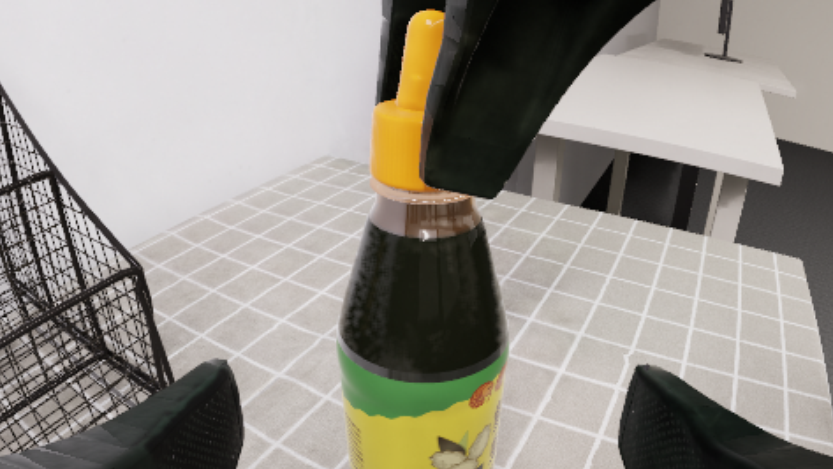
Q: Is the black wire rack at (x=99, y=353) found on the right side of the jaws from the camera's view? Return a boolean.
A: false
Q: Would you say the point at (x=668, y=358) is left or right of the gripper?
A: right
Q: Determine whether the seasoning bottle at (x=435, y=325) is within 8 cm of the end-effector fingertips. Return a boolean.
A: true
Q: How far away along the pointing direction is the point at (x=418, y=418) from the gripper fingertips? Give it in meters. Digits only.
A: 0.035
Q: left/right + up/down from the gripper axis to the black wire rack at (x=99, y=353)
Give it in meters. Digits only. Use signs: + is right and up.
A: (-0.191, -0.072)
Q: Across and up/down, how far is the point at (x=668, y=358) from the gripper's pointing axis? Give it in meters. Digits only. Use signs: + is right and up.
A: (0.163, -0.119)
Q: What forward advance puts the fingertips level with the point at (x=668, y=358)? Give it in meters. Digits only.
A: 0.218
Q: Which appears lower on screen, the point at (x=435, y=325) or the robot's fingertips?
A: the robot's fingertips
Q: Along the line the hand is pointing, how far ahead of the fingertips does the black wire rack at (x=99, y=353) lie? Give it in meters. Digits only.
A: 0.144
